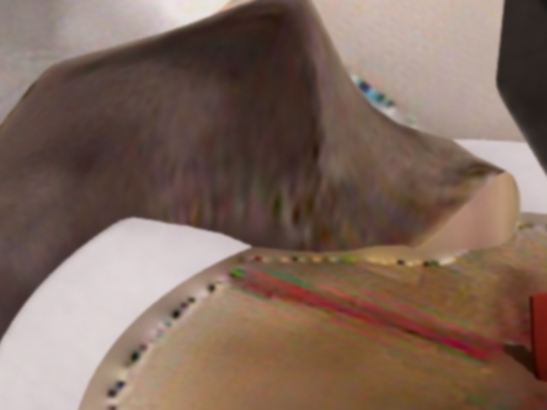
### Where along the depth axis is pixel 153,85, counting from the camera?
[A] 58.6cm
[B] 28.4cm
[A]

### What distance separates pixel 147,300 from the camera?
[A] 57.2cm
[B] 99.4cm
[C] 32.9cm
[A]

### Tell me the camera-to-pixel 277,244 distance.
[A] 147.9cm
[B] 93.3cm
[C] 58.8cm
[C]

